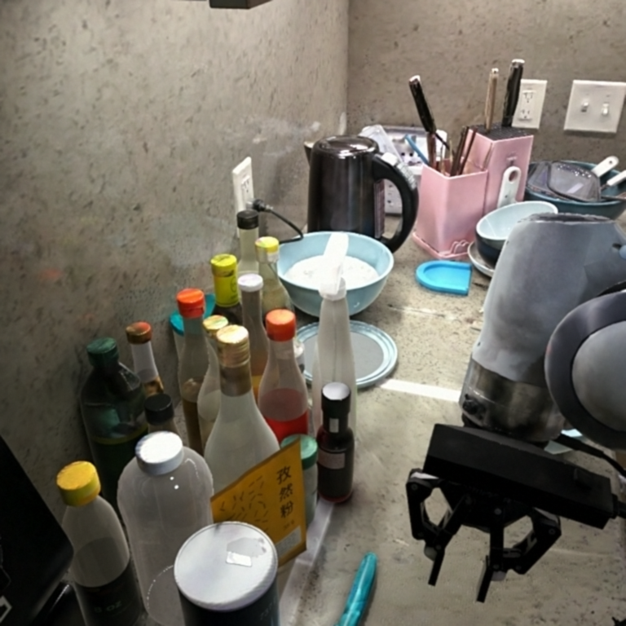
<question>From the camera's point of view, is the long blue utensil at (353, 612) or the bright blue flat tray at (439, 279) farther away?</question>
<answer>Farther: the bright blue flat tray</answer>
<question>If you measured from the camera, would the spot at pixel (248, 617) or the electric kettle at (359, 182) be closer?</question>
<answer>The spot at pixel (248, 617) is nearer.</answer>
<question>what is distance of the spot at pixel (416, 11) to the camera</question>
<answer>Estimated at 151 centimeters.</answer>
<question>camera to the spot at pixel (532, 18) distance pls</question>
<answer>I'd say 145 centimeters.</answer>
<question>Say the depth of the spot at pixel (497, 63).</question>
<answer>About 152 centimeters.</answer>
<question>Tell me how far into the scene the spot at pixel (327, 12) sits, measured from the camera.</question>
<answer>About 138 centimeters from the camera.</answer>
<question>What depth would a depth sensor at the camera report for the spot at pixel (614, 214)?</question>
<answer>130 centimeters.</answer>
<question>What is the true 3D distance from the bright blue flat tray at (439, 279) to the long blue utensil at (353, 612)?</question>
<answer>Close to 73 centimeters.</answer>
